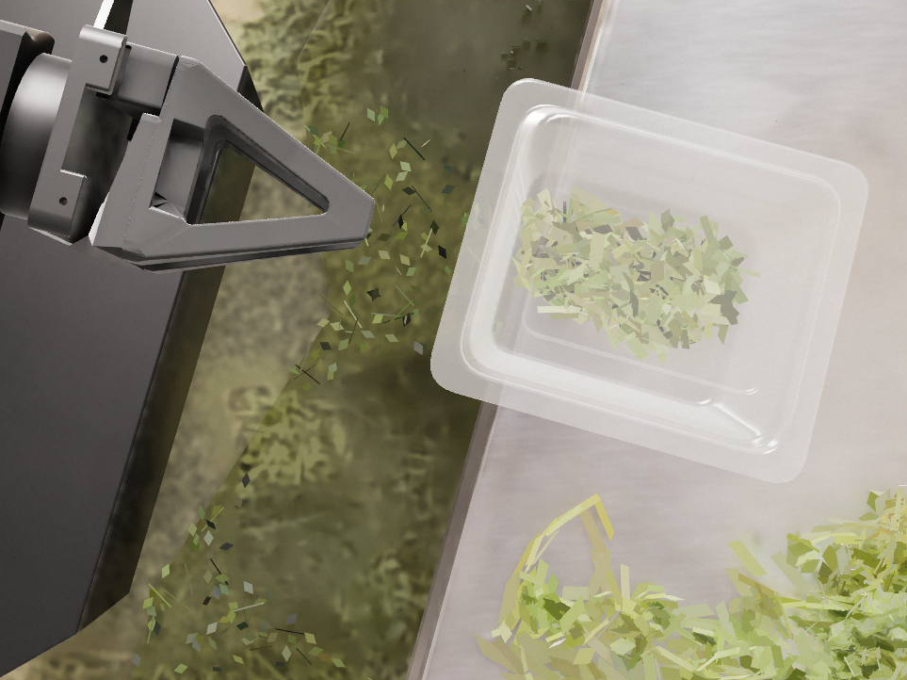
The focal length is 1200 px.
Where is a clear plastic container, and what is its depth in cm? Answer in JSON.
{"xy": [675, 347], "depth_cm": 39.5}
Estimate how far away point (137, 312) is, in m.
0.986
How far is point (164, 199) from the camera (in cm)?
38.6
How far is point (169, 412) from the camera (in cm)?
110.5
